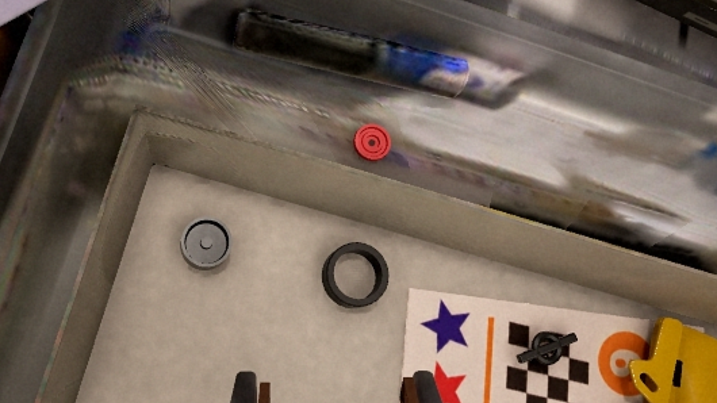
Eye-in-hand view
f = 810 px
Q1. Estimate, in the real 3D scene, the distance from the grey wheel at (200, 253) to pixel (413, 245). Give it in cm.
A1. approximately 7 cm

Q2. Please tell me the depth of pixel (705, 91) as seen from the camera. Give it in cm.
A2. approximately 28 cm

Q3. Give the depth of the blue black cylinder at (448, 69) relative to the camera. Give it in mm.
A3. approximately 276 mm

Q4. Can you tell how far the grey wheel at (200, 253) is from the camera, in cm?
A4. approximately 25 cm

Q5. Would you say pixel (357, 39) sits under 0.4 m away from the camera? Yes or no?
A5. yes

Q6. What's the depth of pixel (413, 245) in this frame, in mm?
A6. approximately 277 mm

